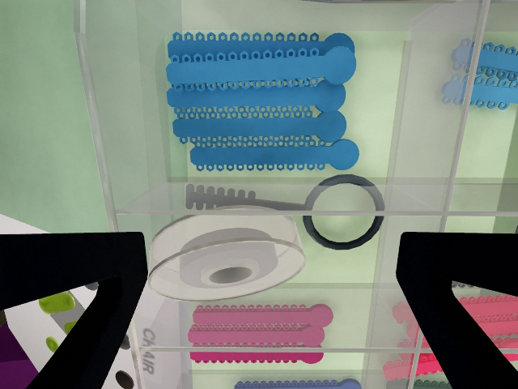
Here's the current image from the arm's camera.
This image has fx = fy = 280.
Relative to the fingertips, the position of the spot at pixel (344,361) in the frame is lower.
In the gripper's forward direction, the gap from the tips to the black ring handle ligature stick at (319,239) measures 25 mm.
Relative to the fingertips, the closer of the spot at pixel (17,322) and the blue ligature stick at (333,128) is the blue ligature stick at (333,128).
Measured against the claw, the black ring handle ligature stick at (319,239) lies right.
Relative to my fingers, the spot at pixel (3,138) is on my left.
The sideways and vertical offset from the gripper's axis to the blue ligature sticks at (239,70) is 10 mm to the left and 53 mm up.
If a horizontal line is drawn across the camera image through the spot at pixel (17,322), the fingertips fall above it.
